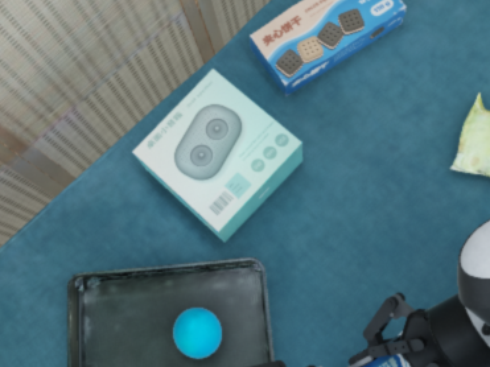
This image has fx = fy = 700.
### With the gripper opened to 0.03 meters, will the blue ball at (200, 328) fit between the fingers?
No.

### How far into the scene is the blue ball at (200, 328), counting from the camera, in metres?
0.91 meters.

